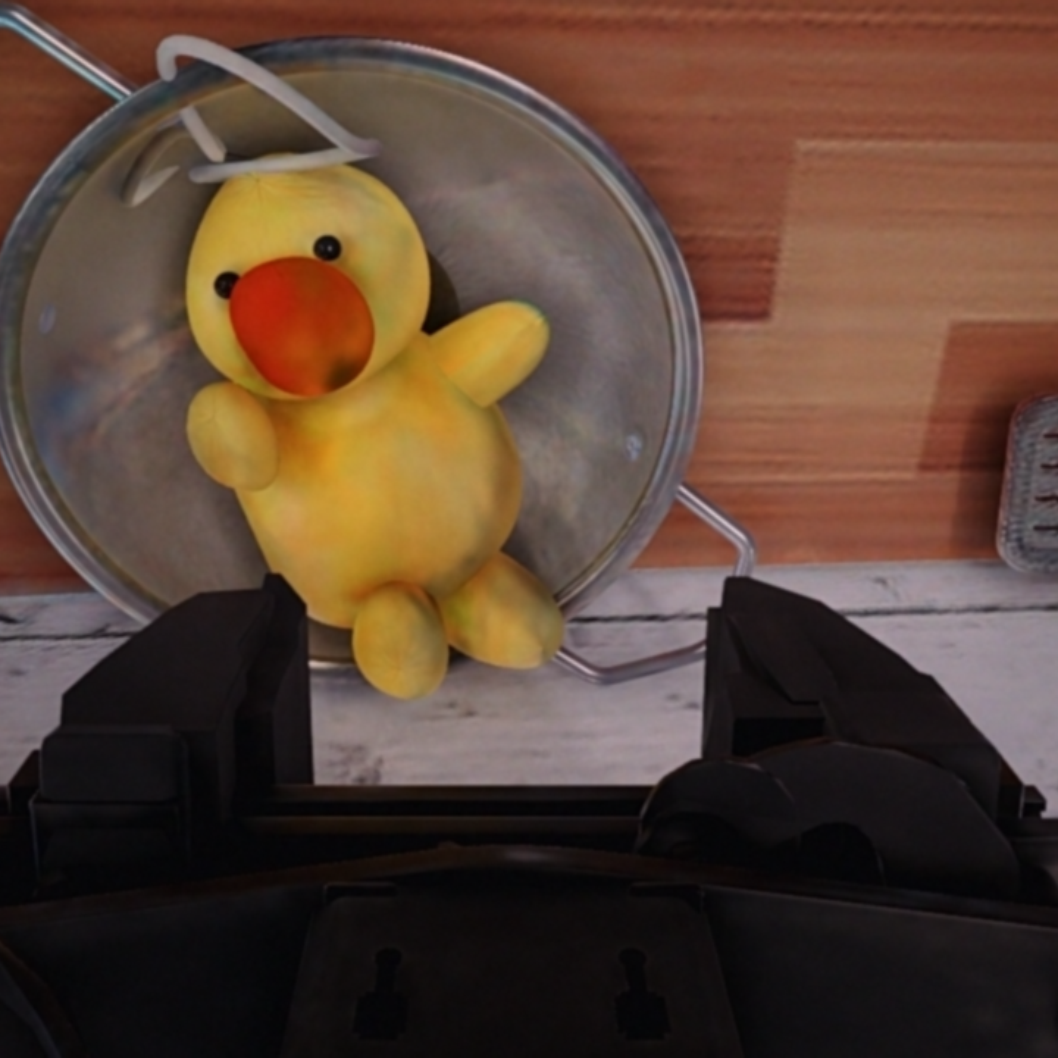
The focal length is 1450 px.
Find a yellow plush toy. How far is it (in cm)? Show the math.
Location: (379, 470)
Opposite edges: (348, 132), (394, 696)
Apparent span = sqrt((394 - 348)^2 + (696 - 132)^2) = 566 px
True span: about 7.8 cm
Distance = focal length * true span / apparent span = 1450 * 7.8 / 566 = 20.0 cm
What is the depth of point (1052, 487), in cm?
24.3
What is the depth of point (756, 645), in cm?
14.3
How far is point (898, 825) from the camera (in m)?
0.114
